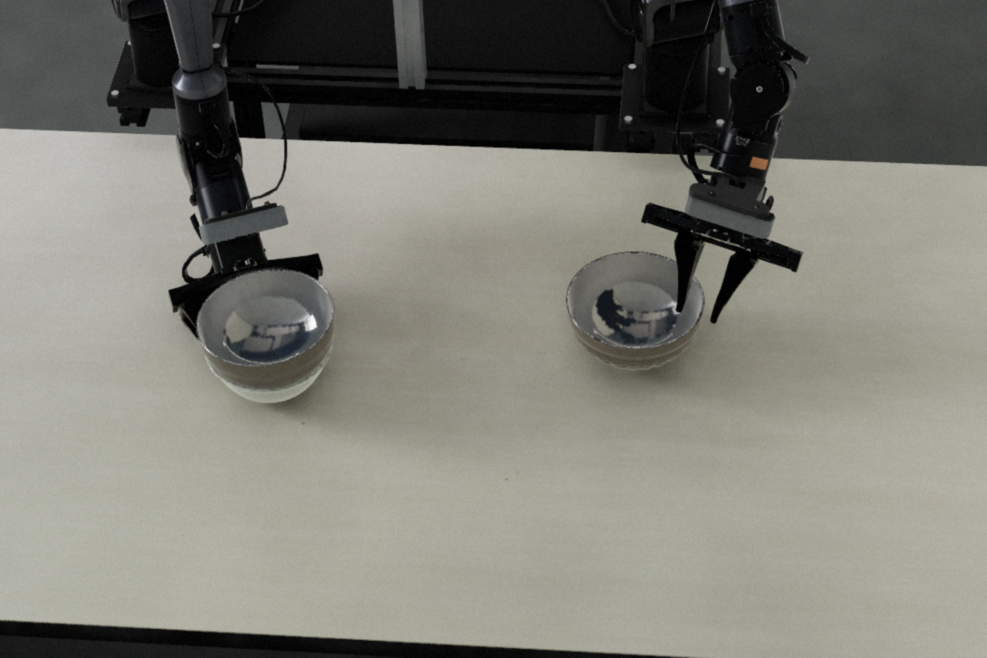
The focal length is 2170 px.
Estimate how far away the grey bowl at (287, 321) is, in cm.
224.9
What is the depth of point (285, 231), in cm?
242.8
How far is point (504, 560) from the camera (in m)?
2.084
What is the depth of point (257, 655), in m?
2.935
